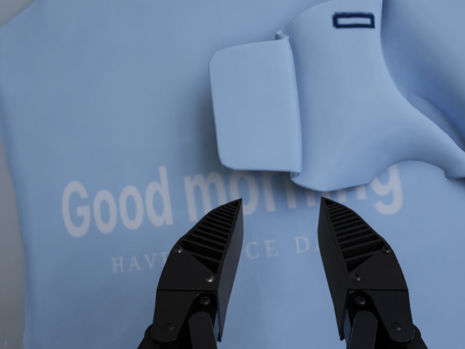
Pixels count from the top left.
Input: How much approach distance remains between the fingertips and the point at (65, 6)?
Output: Roughly 7.4 in
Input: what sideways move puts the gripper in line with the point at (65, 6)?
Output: Left: 7.6 in
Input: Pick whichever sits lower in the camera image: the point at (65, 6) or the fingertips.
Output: The fingertips
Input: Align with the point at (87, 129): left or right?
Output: Left
